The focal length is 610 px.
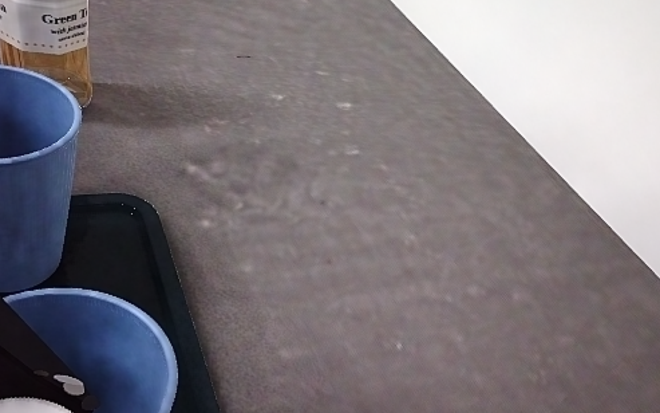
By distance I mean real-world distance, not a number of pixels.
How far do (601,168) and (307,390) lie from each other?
1.278ft

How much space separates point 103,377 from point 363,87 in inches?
18.39

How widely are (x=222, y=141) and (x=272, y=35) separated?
0.223 metres

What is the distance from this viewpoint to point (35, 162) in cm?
29.4

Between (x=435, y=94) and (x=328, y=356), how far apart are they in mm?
401

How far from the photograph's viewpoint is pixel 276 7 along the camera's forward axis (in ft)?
2.494

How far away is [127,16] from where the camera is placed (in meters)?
0.648

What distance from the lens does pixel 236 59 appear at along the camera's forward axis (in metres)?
0.638

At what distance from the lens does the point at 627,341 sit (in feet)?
1.511

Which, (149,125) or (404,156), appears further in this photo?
(404,156)

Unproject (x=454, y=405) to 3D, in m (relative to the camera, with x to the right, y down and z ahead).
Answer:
(0.079, 0.126, 0.376)

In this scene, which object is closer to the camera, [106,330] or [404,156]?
[106,330]

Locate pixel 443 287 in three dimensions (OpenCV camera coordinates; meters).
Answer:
(0.087, 0.062, 0.456)

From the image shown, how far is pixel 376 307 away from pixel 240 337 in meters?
0.101

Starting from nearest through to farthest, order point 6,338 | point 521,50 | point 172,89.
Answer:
point 6,338 < point 172,89 < point 521,50

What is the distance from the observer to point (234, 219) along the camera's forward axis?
17.99 inches

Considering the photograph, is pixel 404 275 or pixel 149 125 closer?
pixel 404 275

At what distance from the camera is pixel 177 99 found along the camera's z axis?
0.556 meters

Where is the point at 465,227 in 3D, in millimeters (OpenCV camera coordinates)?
(117, 18, 520)

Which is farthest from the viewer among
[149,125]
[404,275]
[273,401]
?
[149,125]

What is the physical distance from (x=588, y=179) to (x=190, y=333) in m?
0.431

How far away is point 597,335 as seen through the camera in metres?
0.457

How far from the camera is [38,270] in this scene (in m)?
0.353
